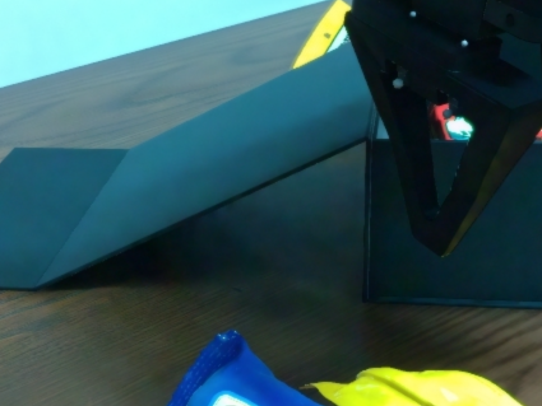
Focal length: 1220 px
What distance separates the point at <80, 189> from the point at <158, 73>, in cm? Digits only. 25.1
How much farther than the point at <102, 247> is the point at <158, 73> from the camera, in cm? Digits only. 35.0
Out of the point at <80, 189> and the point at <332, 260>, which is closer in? point at <332, 260>
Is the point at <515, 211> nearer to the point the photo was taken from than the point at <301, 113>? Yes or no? yes
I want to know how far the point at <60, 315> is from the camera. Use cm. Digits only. 57.1
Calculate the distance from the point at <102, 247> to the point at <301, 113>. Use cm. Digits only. 12.6
